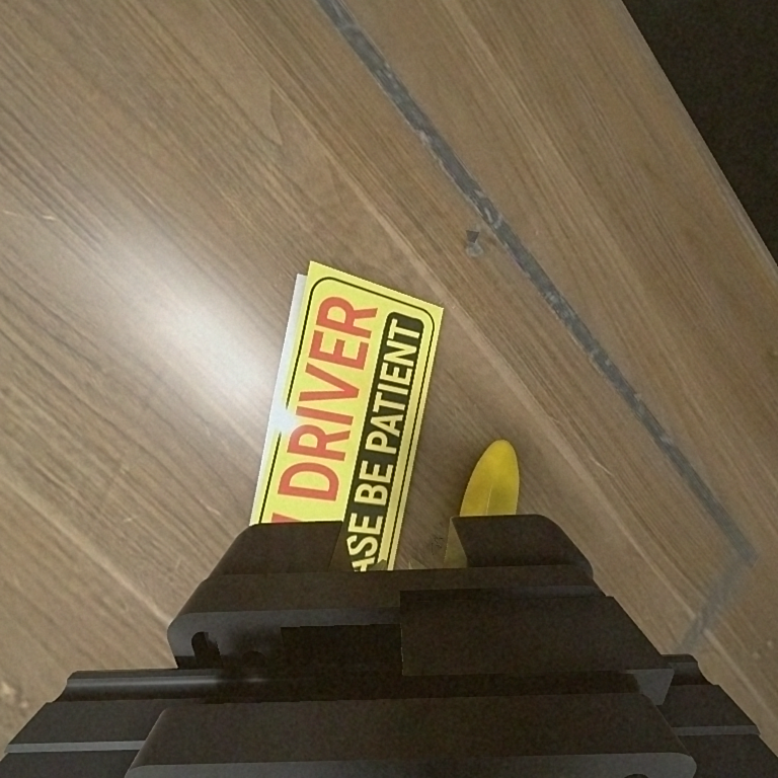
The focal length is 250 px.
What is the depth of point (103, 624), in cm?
14.8
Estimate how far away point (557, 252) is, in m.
0.219
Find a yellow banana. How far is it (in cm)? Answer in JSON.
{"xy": [489, 471], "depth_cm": 17.3}
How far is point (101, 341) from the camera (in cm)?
15.1
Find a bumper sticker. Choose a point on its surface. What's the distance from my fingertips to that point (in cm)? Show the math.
Where the fingertips would meet: at (397, 565), depth ≈ 13.8 cm
Bumper sticker: at (380, 384), depth ≈ 18.1 cm
Forward = object depth - fingertip depth = 18.1 - 13.8 = 4.3 cm
Right of the fingertips ≈ -1.1 cm
Down from the fingertips ≈ -10.2 cm
Total distance = √(forward² + right² + down²) = √(4.3² + (-1.1)² + (-10.2)²) = 11.1 cm
